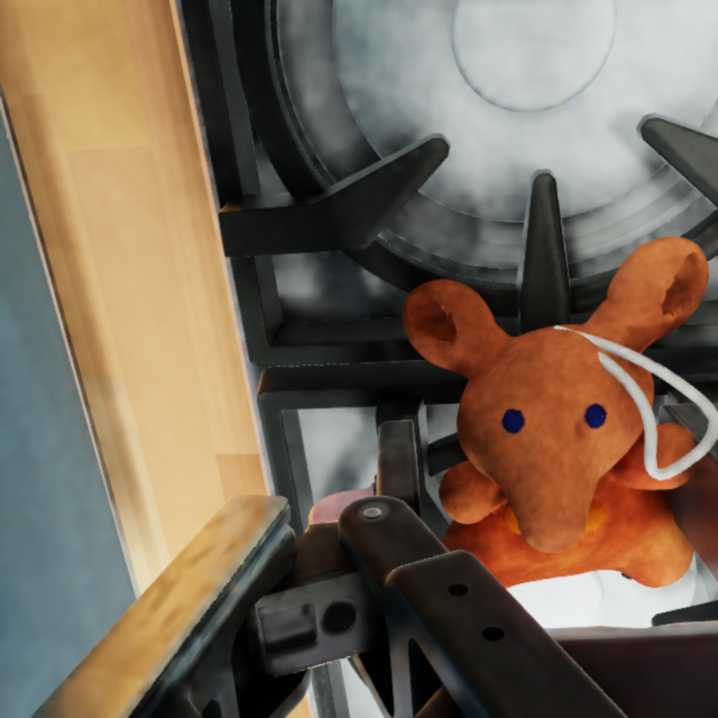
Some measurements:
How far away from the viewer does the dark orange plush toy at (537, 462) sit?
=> It's roughly 13.2cm from the lens.
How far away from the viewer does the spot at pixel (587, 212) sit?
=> It's roughly 17.1cm from the lens.
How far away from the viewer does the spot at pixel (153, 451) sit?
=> It's roughly 23.4cm from the lens.
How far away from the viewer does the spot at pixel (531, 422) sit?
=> It's roughly 13.4cm from the lens.
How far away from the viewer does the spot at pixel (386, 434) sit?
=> It's roughly 15.5cm from the lens.
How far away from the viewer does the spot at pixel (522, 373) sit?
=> It's roughly 13.7cm from the lens.
